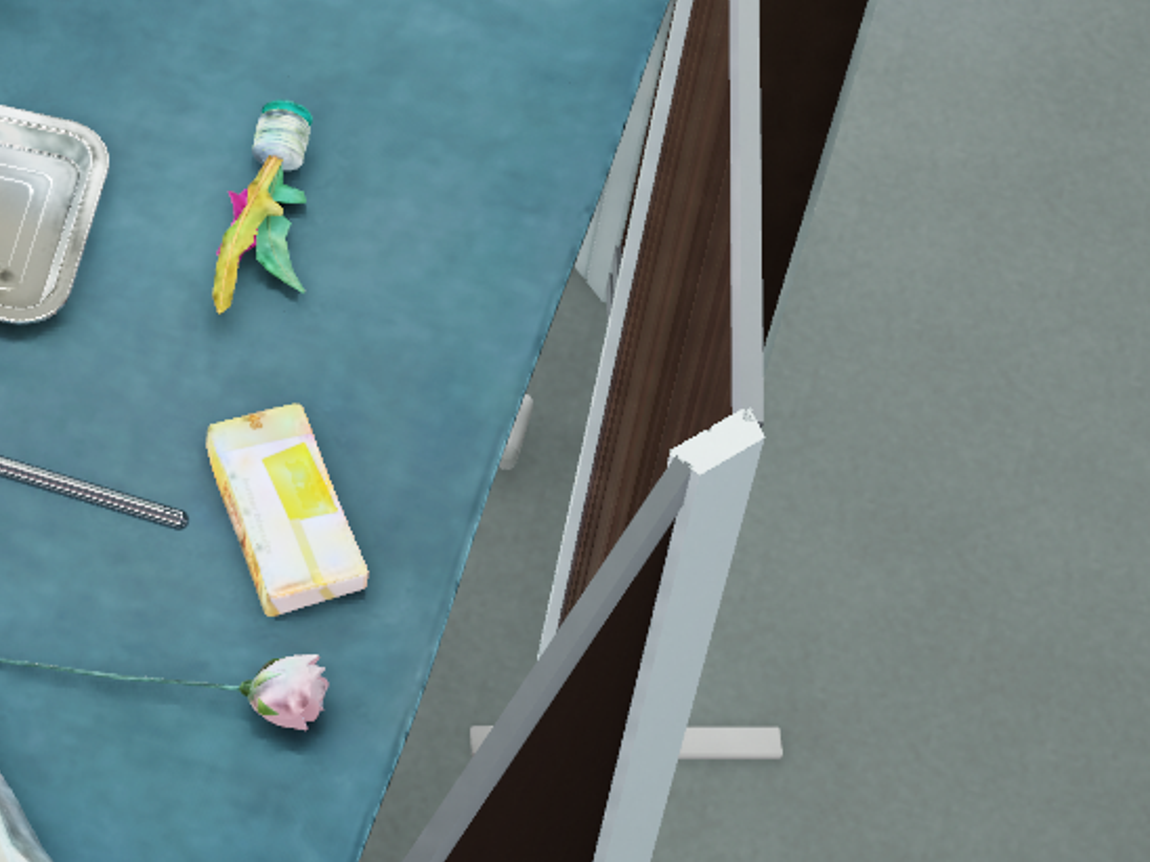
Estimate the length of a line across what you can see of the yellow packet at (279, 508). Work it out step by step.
Physical size ~ 7.3 cm
Endpoints: (233, 526), (333, 489)
Size in the image = sqrt((333 - 233)**2 + (526 - 489)**2) = 107 px
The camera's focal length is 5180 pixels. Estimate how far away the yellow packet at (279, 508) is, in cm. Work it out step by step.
Distance = focal length * physical size / size in the image = 5180 * 7.3 / 107 = 353.4 cm
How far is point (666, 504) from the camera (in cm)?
235.3
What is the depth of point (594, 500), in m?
3.108
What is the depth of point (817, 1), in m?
3.194
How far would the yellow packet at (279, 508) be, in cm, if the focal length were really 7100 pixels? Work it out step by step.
Distance = focal length * physical size / size in the image = 7100 * 7.3 / 107 = 484.4 cm
